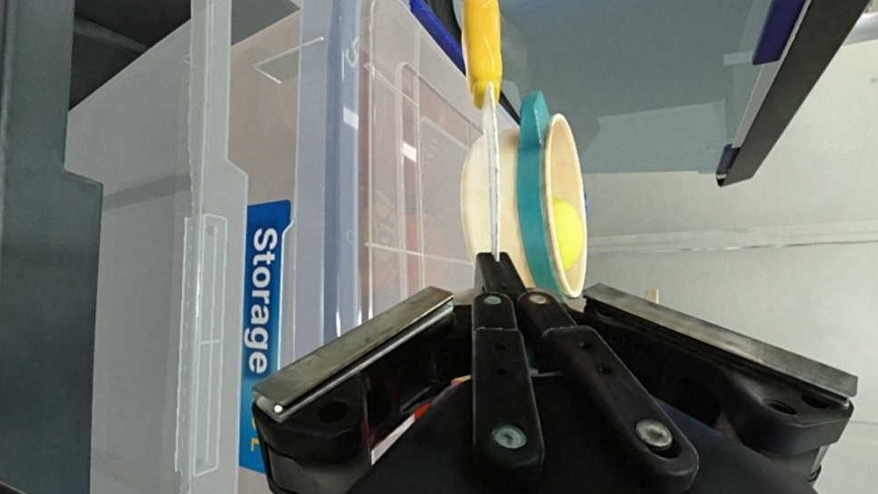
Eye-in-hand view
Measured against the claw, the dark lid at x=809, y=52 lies right.
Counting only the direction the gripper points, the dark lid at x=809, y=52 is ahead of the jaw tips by 230 mm.
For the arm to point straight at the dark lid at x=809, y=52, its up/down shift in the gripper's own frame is 89 mm up.
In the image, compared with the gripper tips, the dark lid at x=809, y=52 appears higher.
